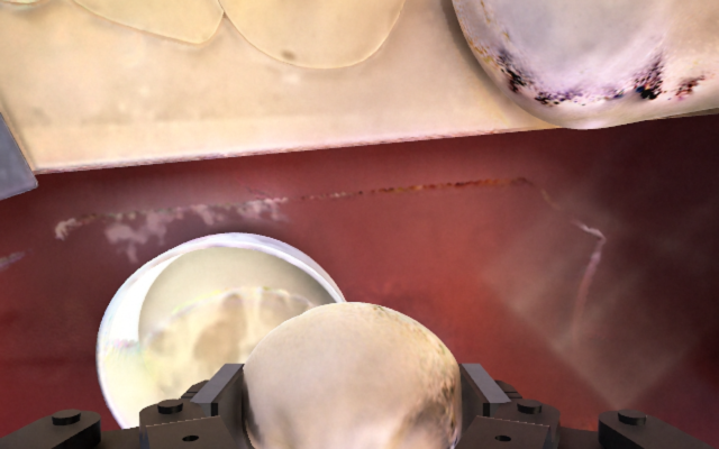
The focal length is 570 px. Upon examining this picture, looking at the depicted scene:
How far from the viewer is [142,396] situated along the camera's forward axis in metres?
0.304

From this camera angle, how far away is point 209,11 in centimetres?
26.6

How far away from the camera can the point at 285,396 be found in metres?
0.131

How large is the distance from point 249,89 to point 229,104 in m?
0.013

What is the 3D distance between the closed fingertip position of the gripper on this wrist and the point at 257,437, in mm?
32

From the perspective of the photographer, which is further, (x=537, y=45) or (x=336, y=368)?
(x=537, y=45)

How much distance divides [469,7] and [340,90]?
7.2 centimetres

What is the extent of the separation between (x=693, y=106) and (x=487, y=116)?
0.089 metres

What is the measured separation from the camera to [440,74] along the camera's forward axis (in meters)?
0.278

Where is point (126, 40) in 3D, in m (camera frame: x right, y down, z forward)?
(-0.111, -0.087, 0.270)

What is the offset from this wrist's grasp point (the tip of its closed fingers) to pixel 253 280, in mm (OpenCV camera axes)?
(-54, -20, 143)

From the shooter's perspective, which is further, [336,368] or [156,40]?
[156,40]

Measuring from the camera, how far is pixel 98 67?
0.272 m

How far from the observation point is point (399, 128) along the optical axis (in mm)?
283

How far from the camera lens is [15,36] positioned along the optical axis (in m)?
0.268

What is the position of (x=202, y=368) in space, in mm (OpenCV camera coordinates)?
(-86, 79, 312)

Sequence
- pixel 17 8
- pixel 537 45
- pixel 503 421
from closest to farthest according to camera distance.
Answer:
1. pixel 503 421
2. pixel 537 45
3. pixel 17 8

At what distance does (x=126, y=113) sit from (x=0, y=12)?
7.1 cm

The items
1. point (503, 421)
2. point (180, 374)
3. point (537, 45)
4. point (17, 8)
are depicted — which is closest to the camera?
point (503, 421)

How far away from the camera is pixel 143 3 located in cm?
26.4

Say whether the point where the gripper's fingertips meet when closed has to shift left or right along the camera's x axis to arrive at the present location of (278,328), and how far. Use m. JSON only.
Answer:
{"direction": "left", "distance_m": 0.019}

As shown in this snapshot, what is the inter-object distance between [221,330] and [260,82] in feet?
0.431

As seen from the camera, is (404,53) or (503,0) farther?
(404,53)

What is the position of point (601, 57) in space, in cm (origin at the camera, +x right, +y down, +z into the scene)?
(9.3, -6.4, 21.8)

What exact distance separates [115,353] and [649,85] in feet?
0.903

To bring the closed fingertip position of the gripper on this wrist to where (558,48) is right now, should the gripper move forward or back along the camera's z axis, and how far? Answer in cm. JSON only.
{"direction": "forward", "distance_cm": 6.4}

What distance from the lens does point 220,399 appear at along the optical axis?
0.413ft
